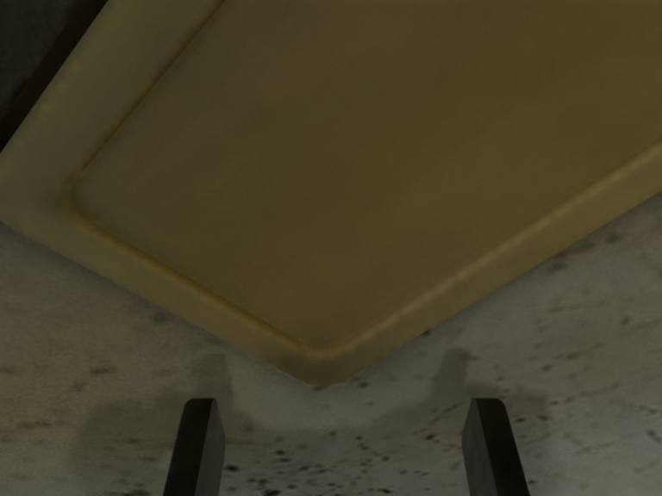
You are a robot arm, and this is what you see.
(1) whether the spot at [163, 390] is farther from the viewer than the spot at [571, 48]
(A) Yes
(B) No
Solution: (A) Yes
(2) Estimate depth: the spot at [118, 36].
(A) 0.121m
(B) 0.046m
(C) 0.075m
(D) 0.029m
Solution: (C) 0.075m
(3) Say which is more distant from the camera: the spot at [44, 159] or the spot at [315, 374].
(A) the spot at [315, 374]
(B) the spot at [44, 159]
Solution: (A) the spot at [315, 374]
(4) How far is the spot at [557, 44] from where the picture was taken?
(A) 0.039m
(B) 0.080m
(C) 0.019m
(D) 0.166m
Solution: (B) 0.080m
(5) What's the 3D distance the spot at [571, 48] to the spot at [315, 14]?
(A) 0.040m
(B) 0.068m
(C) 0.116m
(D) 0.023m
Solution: (A) 0.040m
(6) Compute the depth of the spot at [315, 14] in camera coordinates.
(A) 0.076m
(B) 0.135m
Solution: (A) 0.076m
